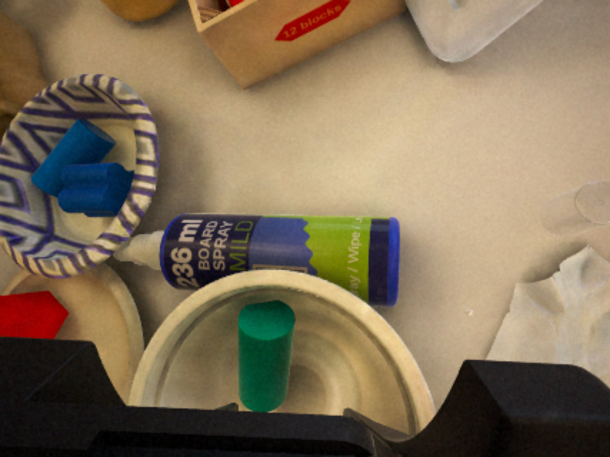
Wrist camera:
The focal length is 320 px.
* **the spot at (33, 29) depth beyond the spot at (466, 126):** 12.1 cm
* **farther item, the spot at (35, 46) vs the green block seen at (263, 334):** the spot at (35, 46)
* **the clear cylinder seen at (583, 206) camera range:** 14.7 cm
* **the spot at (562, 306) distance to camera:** 16.6 cm
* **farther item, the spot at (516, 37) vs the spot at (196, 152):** the spot at (196, 152)
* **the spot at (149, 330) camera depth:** 24.1 cm
